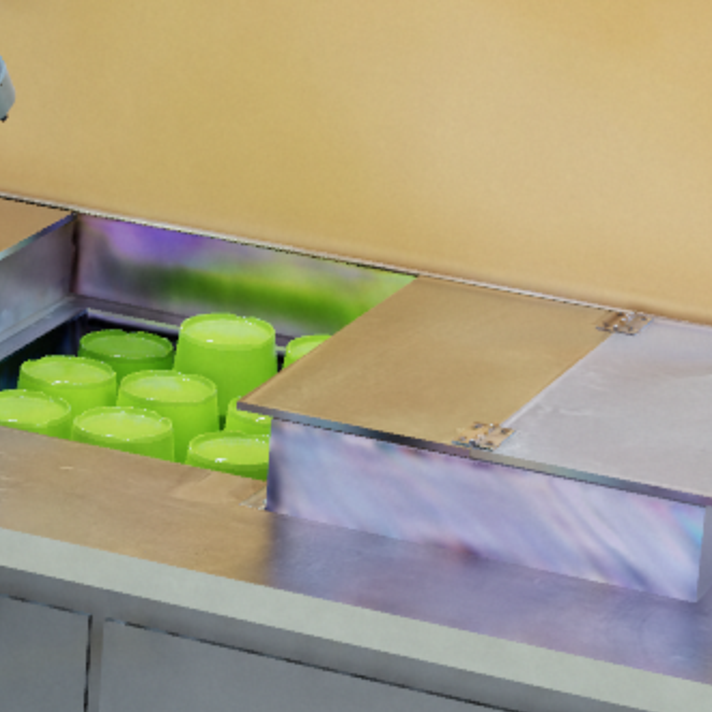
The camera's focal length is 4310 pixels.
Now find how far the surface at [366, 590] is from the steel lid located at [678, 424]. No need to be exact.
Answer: 0.4 m.
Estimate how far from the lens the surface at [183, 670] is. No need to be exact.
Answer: 3.8 m.
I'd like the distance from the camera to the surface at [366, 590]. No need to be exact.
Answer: 3.7 m.
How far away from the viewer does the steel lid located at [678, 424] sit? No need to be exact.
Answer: 3.9 m.
